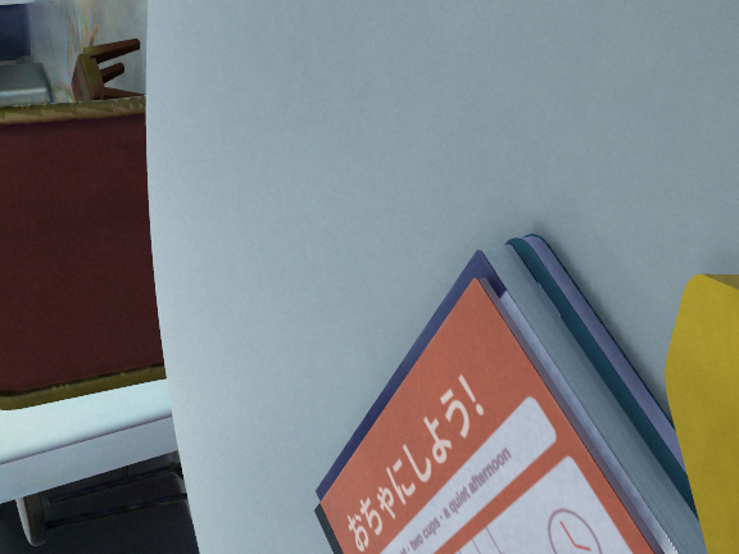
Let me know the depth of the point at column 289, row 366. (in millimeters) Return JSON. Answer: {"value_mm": 426}
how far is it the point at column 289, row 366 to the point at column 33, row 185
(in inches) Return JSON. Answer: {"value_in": 27.0}
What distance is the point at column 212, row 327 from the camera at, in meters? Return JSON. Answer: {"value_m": 0.515}
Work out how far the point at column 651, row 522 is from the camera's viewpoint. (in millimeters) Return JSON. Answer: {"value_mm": 210}
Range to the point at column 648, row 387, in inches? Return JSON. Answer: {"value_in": 8.9}
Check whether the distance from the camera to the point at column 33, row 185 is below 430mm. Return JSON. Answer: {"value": false}
